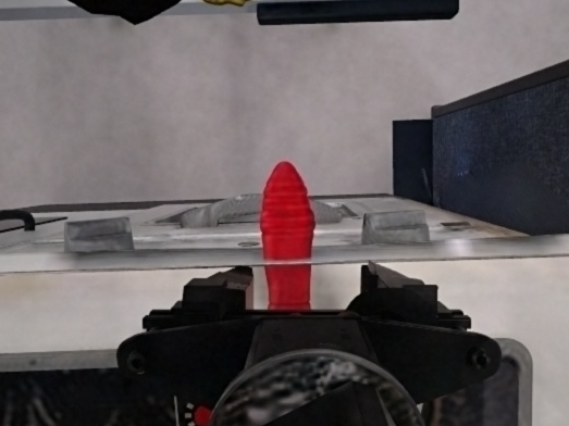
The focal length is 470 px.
Where along the depth axis is the kitchen utensil at <293, 228>, counting from the camera?
=> 201 mm
What's the depth to the spot at pixel <57, 132>?
=> 907 mm
In this image, which is closer: the spot at pixel <515, 305> or the spot at pixel <52, 203>?
=> The spot at pixel <515, 305>
depth from camera for the spot at pixel <349, 127>
=> 891 mm
